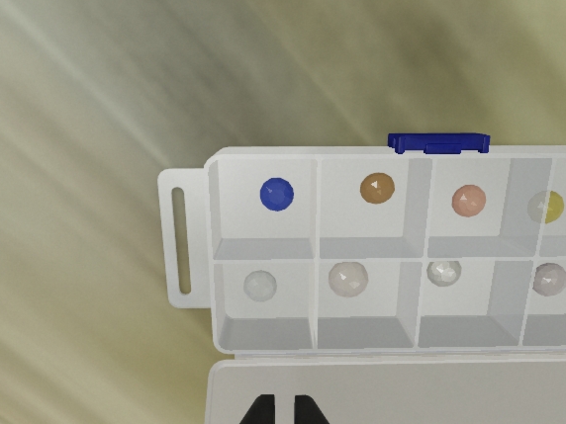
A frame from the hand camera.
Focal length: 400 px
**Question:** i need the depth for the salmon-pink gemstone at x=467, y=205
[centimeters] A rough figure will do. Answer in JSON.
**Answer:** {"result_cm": 13}

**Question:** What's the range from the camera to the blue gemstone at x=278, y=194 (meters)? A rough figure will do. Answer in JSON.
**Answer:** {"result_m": 0.13}

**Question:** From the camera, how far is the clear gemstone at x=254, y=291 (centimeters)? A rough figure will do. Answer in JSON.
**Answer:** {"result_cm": 14}

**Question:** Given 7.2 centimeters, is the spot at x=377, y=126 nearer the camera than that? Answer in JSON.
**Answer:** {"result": false}

